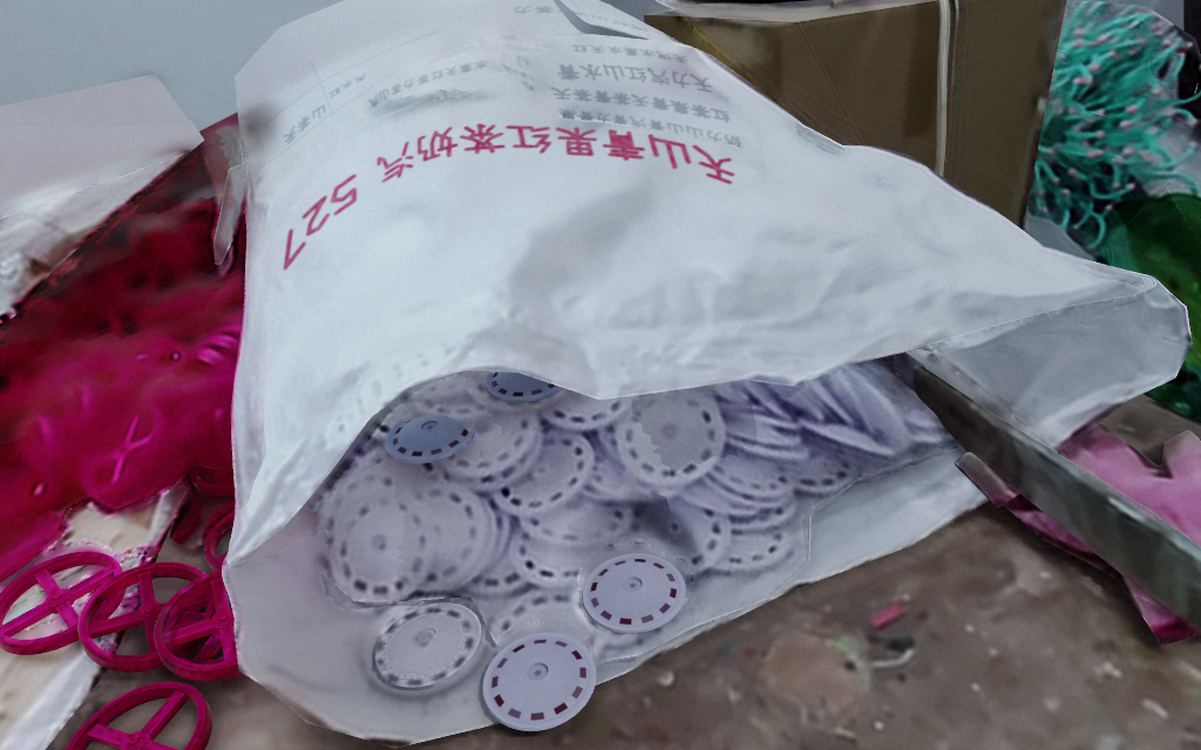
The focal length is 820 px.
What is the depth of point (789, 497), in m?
0.461
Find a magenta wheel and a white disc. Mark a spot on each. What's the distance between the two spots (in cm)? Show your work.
Magenta wheel: at (201, 672), depth ≈ 39.5 cm
White disc: at (547, 681), depth ≈ 36.9 cm
Gap across the image ≈ 16.9 cm
Depth gap = 39.5 - 36.9 = 2.6 cm
Distance = √(gap across the image² + depth gap²) = √(16.9² + 2.6²) = 17.1 cm
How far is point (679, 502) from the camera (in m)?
0.434
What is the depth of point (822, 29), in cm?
96.8
